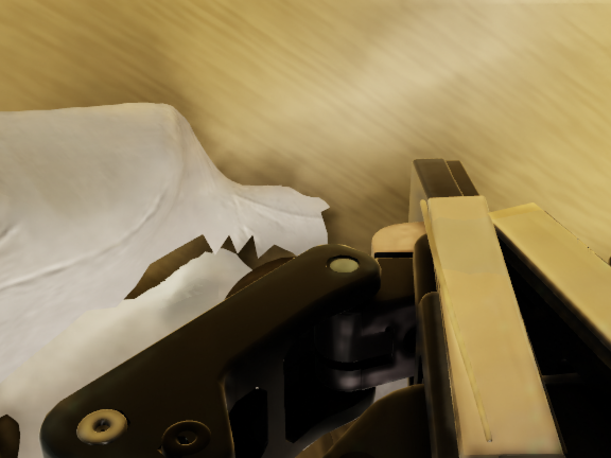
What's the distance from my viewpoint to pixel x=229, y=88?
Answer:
Approx. 0.221 m
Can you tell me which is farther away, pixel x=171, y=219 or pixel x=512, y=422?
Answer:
Pixel x=171, y=219
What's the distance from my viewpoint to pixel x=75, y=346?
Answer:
Approx. 0.263 m
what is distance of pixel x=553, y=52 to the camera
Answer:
Approx. 0.218 m
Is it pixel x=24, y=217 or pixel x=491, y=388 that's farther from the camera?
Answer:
Pixel x=24, y=217
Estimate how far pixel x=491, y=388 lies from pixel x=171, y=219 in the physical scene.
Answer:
Approx. 0.125 m
